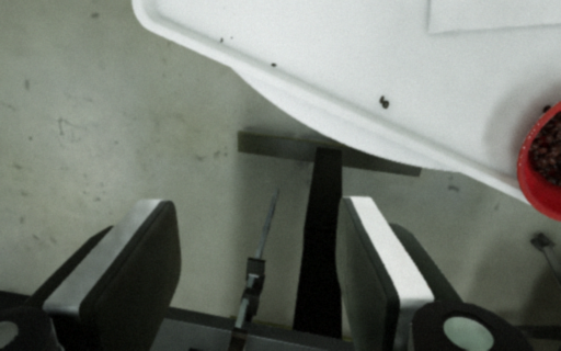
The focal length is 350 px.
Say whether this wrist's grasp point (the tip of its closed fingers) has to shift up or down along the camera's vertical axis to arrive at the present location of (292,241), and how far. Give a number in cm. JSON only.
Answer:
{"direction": "down", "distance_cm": 25.1}

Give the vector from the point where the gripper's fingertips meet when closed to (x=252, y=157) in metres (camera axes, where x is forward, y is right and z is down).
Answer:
(1.193, -0.096, -0.078)

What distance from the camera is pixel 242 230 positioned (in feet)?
4.64

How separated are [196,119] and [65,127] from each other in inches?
20.80

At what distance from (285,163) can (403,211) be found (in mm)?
462

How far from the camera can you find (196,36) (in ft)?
1.35

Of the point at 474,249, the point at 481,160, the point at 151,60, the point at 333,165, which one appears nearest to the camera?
the point at 481,160

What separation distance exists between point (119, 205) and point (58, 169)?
278 mm

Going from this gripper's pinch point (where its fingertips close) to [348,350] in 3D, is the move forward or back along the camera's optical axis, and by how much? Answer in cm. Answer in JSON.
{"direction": "forward", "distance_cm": 29.3}

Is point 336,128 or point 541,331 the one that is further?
point 541,331

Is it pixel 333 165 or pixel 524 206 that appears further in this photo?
pixel 524 206

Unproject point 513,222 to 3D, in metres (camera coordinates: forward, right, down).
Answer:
(1.237, 0.817, 0.163)

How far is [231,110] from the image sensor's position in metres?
1.22

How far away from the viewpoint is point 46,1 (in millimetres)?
1159

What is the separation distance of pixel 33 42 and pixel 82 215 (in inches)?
27.12

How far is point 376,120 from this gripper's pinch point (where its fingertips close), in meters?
0.36

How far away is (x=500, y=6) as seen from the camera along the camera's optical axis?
1.204ft

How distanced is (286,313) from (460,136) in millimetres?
1316

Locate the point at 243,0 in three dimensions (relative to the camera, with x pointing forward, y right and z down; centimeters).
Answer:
(40.3, -4.2, -20.0)

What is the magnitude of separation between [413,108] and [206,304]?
4.729 feet

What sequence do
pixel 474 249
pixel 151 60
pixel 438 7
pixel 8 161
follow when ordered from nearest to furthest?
pixel 438 7, pixel 151 60, pixel 474 249, pixel 8 161

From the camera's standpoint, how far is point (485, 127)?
422 millimetres

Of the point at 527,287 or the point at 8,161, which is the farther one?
the point at 8,161

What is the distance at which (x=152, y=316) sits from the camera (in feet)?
0.22

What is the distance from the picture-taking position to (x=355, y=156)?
1.15m

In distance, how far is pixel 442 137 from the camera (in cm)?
43.3

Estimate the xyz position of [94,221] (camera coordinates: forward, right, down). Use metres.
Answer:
(1.500, -0.790, 0.193)
